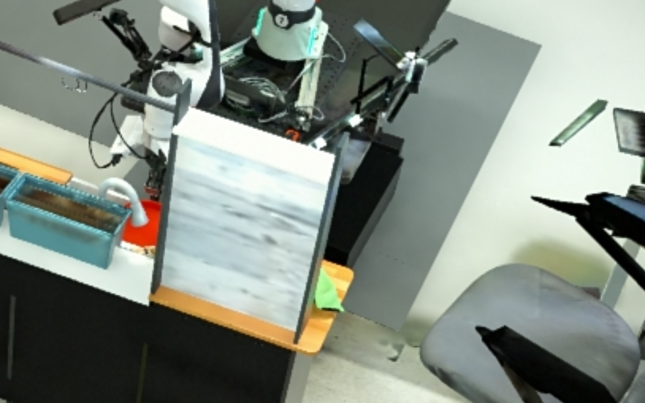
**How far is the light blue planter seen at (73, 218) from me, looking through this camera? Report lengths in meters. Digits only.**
3.0

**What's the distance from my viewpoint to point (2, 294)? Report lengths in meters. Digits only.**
3.2

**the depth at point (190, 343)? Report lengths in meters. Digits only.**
3.1

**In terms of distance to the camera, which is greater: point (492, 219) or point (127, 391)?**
point (492, 219)

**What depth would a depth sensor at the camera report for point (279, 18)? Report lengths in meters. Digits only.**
3.4

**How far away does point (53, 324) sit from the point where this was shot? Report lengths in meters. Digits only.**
3.2

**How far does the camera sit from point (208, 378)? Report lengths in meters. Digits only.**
3.2

